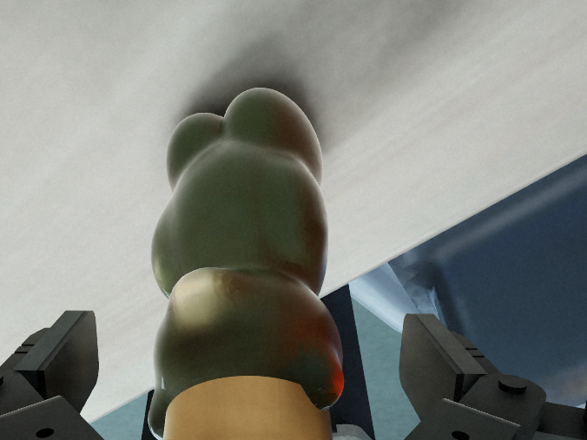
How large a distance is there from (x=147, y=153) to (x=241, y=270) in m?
0.10

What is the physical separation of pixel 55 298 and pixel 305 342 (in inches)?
7.91

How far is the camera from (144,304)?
0.924ft

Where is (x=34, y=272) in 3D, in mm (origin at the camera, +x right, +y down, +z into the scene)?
(-134, 27, 260)

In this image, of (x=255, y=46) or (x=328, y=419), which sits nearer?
(x=328, y=419)

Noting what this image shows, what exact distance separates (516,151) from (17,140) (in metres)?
0.20

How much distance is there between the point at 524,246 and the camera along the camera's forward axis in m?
0.43

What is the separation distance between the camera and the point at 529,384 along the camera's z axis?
105 mm

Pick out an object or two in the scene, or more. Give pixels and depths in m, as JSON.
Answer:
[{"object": "honey bottle", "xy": [244, 272], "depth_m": 0.132}]

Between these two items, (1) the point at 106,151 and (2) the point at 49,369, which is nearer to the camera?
(2) the point at 49,369

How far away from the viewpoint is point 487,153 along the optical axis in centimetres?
22.8

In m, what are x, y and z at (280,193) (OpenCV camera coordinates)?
(-0.004, -0.007, 0.154)

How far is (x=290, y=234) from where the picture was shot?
0.15 meters

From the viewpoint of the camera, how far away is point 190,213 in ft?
0.51

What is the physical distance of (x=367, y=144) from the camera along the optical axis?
22.1cm

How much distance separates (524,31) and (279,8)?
0.282ft

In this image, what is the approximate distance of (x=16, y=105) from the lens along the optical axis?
0.20 meters

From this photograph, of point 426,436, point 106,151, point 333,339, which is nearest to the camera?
point 426,436
